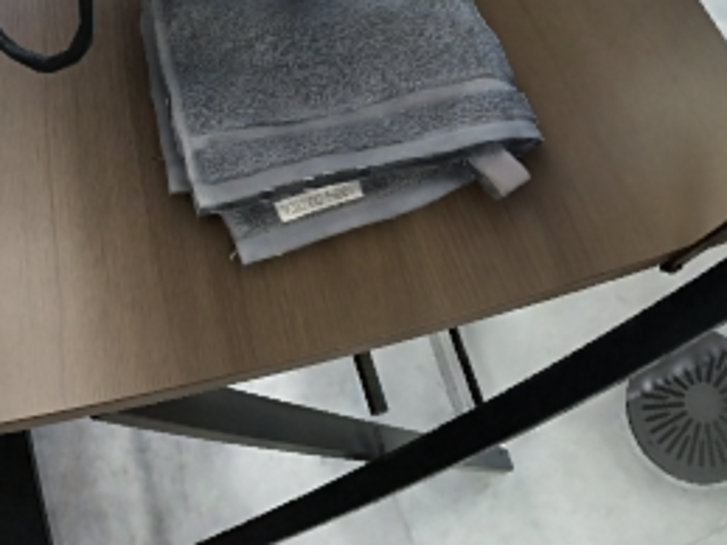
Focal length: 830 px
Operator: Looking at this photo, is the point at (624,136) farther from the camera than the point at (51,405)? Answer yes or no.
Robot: yes
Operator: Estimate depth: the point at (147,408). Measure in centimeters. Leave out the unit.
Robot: 39.2
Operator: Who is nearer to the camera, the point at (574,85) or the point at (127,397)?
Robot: point at (127,397)
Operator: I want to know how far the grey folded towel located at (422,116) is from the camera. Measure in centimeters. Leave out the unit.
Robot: 38.9
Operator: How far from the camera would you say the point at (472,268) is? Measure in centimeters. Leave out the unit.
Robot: 38.3
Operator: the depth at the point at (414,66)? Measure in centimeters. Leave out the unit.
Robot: 39.9
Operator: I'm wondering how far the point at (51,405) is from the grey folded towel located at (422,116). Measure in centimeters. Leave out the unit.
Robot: 21.6
